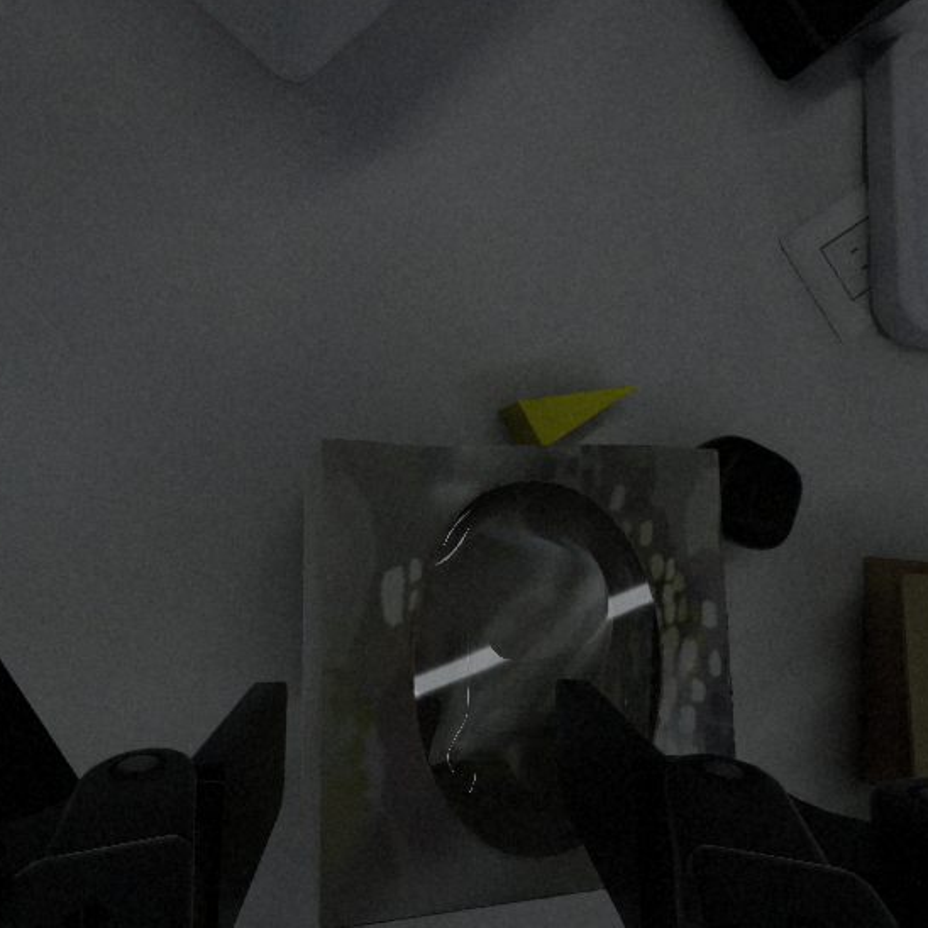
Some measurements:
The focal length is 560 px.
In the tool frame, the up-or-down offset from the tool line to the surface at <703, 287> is 6.6 inches up.
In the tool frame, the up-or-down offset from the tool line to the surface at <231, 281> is 5.9 inches up.
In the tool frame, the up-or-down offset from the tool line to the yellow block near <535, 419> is 3.3 inches up.
